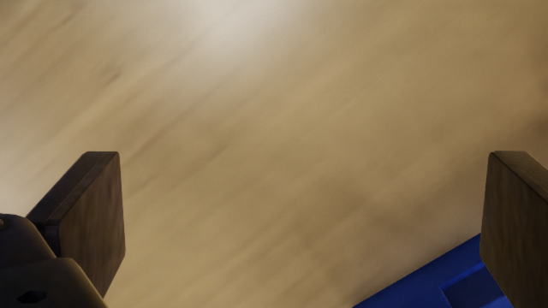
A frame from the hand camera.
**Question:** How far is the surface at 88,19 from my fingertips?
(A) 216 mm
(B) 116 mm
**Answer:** B

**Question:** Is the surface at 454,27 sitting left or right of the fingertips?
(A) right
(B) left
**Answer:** A

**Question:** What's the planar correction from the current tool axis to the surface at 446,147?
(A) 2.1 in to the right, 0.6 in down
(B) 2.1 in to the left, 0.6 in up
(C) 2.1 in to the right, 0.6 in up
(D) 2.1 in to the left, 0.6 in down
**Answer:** A

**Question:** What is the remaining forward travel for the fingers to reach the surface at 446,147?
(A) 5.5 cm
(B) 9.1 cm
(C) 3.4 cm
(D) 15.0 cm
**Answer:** B

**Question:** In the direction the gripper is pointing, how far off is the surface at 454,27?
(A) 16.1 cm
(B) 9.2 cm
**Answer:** B

